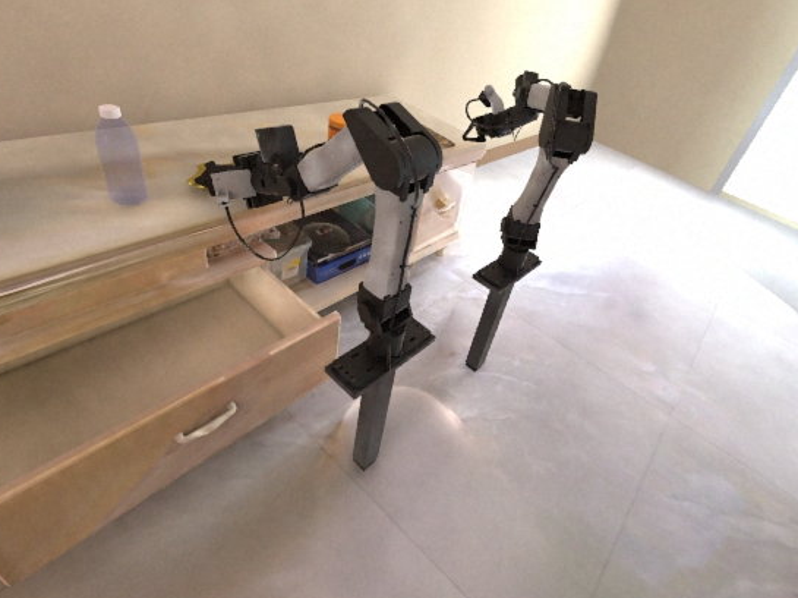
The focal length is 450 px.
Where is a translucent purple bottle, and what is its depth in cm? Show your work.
Pixel: (123, 182)
Edge pixels: (111, 118), (130, 206)
Size in the image = √((130 − 111)² + (206 − 118)²) = 90 px
Real size ≈ 16.4 cm
Distance = focal length × real size ÷ size in the image = 450 × 16.4 ÷ 90 = 82.0 cm
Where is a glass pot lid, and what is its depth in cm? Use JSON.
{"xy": [324, 242], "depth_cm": 131.1}
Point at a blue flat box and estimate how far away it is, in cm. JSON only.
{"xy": [328, 268], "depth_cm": 132.0}
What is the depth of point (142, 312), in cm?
107.3
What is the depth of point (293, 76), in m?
1.403
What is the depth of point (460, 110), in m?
2.184
